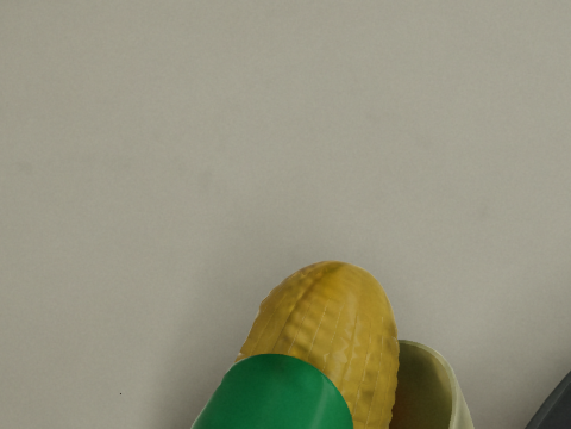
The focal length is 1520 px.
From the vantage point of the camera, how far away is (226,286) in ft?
1.317

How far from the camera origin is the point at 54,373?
1.284 ft

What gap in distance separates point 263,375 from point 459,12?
15.1 cm

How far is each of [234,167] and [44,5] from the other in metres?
0.073

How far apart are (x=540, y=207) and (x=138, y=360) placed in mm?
116

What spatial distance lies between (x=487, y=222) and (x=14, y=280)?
0.127 meters

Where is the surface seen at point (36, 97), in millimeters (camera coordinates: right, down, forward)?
(-69, -32, 418)

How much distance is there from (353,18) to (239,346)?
0.101m

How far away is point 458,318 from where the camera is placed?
401 mm

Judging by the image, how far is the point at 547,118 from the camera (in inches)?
16.61

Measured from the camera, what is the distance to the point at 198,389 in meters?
0.392

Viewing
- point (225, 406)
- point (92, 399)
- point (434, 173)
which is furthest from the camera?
point (434, 173)

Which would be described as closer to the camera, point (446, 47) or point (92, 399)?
point (92, 399)

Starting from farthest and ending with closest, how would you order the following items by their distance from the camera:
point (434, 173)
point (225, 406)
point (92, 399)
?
point (434, 173) → point (92, 399) → point (225, 406)

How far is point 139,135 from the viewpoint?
1.362 ft

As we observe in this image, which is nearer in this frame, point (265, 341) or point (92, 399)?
point (265, 341)

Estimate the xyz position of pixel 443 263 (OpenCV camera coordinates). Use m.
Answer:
(0.042, 0.013, 0.406)

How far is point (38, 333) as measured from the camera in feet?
1.296

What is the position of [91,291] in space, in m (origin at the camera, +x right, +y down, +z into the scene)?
(-0.051, 0.020, 0.399)

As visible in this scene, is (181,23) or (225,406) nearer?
(225,406)

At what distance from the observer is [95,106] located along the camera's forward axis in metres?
0.418

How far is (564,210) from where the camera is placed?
41.3 centimetres

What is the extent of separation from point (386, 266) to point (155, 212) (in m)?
0.063
